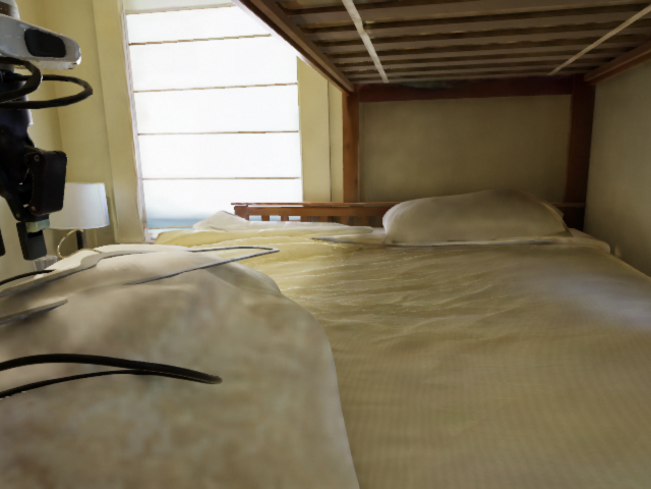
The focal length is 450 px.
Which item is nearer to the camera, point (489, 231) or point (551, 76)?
point (489, 231)

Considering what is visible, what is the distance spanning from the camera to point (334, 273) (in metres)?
1.316

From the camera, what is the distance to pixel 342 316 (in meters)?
0.920

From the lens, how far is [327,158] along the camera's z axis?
86.66 inches

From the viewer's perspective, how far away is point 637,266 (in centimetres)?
142.9

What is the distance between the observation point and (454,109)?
6.766 ft

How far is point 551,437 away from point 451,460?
0.428 feet

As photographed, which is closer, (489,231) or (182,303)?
(182,303)

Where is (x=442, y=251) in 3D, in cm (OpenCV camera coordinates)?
(41.5, 2.3, 155.6)

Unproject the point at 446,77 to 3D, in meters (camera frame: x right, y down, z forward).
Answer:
(0.496, -0.683, 1.811)

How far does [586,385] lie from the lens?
0.592 metres

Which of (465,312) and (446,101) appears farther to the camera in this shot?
(446,101)

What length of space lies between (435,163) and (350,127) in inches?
17.65

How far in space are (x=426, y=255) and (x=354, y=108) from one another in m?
0.865

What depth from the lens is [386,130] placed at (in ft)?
7.021

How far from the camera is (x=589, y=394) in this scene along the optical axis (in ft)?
1.861

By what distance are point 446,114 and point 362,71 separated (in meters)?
0.557
